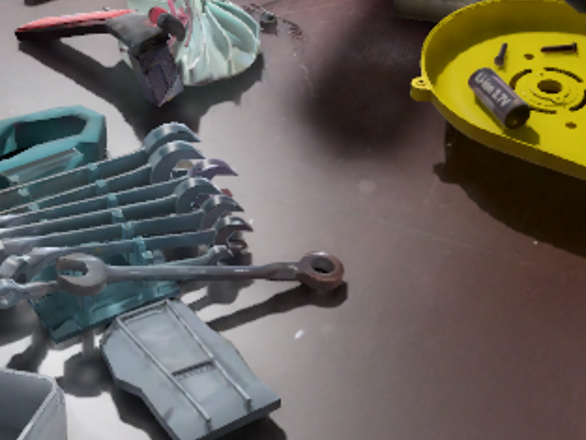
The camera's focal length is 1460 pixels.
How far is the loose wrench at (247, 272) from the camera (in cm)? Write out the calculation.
Actual size ≈ 14.5 cm
Opposite edges: (84, 274), (344, 272)
Apparent size = sqrt((344 - 84)^2 + (274 - 272)^2) = 260 px
Distance from the camera = focal length * actual size / apparent size = 1460 * 14.5 / 260 = 81.4 cm
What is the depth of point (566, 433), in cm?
73.7
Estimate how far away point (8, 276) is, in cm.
74.7
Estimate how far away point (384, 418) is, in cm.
74.1
